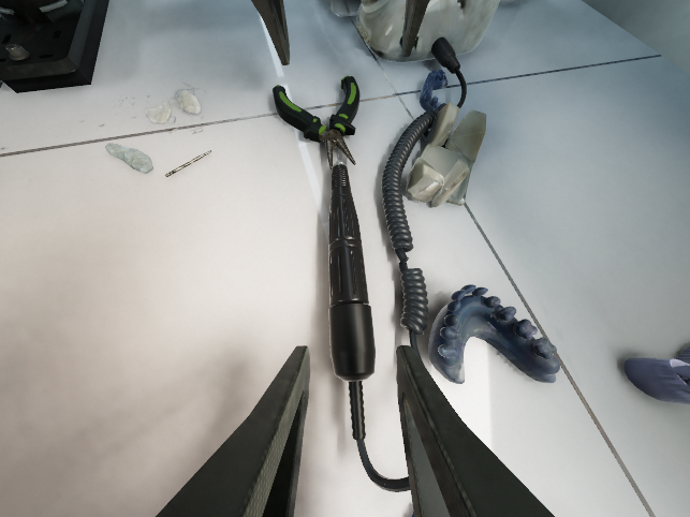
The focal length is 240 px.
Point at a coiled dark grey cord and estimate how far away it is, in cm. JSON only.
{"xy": [392, 173], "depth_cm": 18.6}
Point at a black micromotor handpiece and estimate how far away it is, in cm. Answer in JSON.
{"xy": [352, 349], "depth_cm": 12.1}
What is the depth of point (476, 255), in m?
0.175
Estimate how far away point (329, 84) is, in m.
0.253
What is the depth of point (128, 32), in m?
0.278
